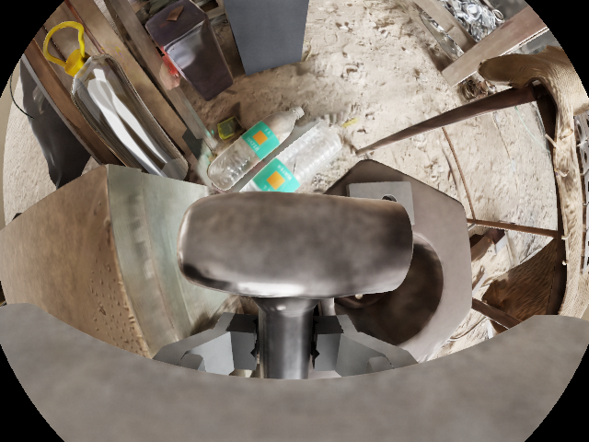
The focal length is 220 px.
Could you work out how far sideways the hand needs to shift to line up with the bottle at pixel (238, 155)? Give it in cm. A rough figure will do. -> 9 centimeters to the left
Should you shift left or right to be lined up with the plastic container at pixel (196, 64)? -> left
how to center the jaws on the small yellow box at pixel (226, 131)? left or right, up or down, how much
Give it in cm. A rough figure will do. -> 13 centimeters to the left / 22 centimeters up
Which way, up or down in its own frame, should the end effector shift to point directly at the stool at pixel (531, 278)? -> down
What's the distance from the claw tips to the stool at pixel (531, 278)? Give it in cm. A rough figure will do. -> 39 centimeters
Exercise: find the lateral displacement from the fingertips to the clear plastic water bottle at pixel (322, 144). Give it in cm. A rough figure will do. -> 7 centimeters to the right
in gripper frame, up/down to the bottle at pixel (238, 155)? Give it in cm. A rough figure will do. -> 15 centimeters up
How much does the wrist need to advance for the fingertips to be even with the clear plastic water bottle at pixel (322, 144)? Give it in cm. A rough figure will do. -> 33 centimeters
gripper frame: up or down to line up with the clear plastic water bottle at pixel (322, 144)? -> up
